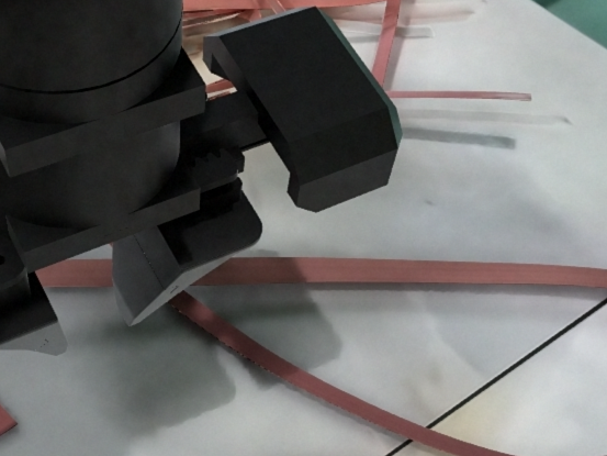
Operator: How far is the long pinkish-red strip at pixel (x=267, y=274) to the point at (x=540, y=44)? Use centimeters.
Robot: 25 centimeters.
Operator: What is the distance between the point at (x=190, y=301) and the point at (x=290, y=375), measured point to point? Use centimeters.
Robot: 5 centimeters.
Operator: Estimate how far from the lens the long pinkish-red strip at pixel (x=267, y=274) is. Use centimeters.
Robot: 46 centimeters.
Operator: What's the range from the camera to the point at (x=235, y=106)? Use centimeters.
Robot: 32 centimeters.
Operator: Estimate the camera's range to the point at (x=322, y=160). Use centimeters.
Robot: 31 centimeters.
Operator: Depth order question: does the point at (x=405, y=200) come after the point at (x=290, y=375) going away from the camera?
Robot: Yep.
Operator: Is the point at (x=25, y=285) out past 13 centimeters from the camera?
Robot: Yep.
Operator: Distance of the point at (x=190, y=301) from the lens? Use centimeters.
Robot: 45 centimeters.
